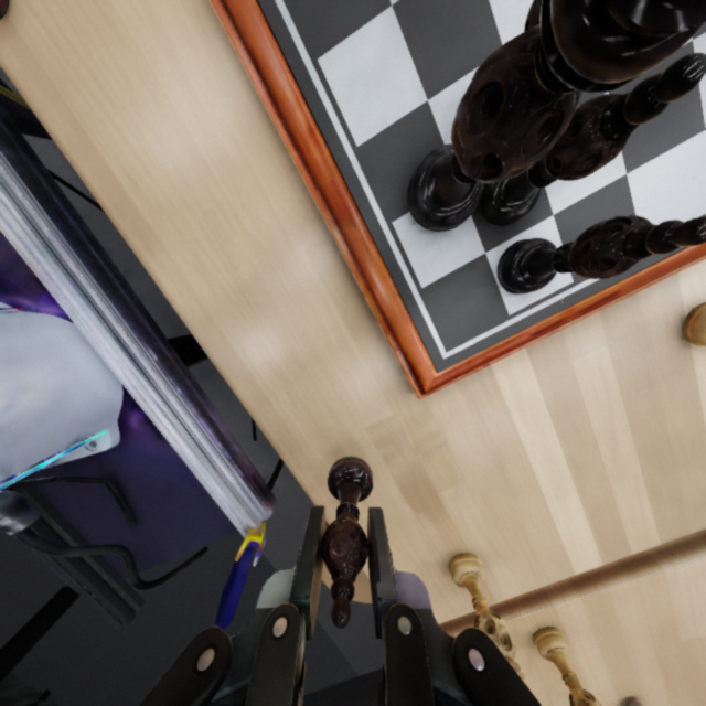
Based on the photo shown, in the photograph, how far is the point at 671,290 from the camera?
0.150 m

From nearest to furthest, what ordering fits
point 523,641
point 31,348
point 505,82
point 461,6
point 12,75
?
point 505,82, point 461,6, point 12,75, point 31,348, point 523,641

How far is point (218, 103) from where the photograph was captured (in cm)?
12.5

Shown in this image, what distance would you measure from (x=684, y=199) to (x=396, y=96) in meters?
0.163

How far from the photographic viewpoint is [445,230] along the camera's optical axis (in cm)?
11.9

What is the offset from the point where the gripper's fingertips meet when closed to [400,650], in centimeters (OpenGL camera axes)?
(1.7, 0.2, 5.1)

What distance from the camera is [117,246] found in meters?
1.049

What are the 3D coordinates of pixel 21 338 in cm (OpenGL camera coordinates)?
(-29.0, 1.3, -19.4)

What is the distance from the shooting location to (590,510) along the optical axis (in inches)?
7.60

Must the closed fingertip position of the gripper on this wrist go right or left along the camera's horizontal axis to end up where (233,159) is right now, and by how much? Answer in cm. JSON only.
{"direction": "left", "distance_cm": 6.7}

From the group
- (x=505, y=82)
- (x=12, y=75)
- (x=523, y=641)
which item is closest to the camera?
(x=505, y=82)

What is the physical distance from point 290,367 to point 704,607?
46.6 centimetres

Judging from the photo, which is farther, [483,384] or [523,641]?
[523,641]

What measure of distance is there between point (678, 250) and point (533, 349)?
84mm

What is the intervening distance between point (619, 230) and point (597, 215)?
6.5 cm

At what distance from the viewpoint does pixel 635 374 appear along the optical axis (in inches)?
6.44

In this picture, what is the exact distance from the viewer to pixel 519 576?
211mm

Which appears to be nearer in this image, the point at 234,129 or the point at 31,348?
the point at 234,129

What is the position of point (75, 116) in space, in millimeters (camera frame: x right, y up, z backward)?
(-157, 134, -126)

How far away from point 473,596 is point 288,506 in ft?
5.061

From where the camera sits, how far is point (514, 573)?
0.210 m

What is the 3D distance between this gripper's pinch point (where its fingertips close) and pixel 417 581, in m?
0.041

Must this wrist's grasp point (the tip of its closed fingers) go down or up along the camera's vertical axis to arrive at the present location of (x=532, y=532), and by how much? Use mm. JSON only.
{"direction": "down", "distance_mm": 75}

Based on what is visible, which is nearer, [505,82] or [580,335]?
[505,82]

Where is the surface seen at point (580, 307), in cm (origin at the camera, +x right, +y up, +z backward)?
(13.7, 2.7, -13.3)

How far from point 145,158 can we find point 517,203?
208 mm

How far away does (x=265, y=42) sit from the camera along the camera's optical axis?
10.4cm
